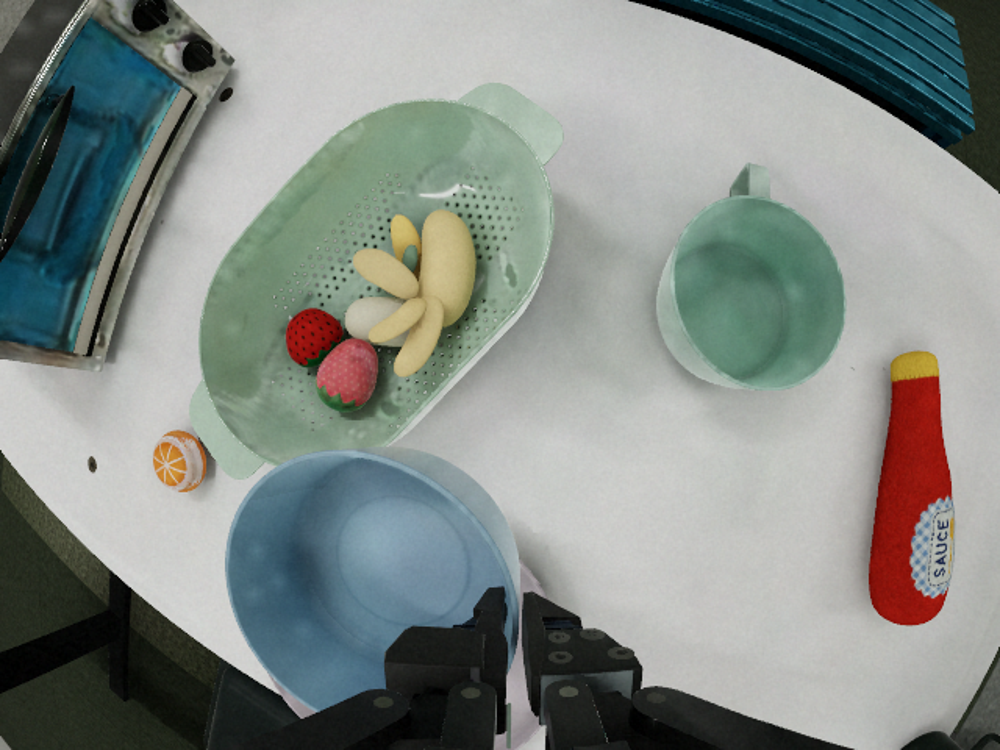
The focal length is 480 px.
How far in front of the tool tip does the red strawberry near 313,335 sit along the tool axis, ignoring sideways offset? Answer in millimetres. 161
remaining gripper advance to the red ketchup bottle near 896,566? Answer in millimetres. 97
Would moving the gripper 100 millimetres in its pointing direction leave it still before the toy orange near 185,463? Reply YES or NO. YES
Along the direction of approach, how far does the pink strawberry near 346,377 lie ahead of the tips? Answer in millimetres. 156
